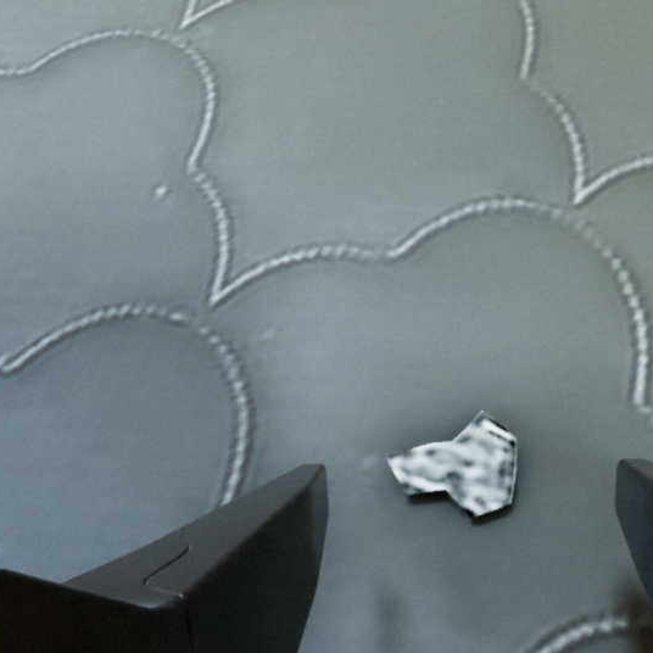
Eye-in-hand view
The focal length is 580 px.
- how far forward along the approach axis is the surface at [18, 94] relative to the finger tips
No need to be exact.
- 0.12 metres.
- Given the gripper's current pointing direction, how far ahead of the fingertips is the small crumpled scrap at [474, 478]? No need to be exact.
- 0.03 metres.
- Measure the sideways offset of the surface at [18, 94] from the jaws. No need to be exact.
- 0.15 metres to the left.
- What about the surface at [427, 597], within 0.037 metres of the jaw tips? True or false?
- False.
- What's the image-vertical offset of the surface at [18, 94] from the gripper's line in the wrist camera? No need to be exact.
- 0.09 metres up.
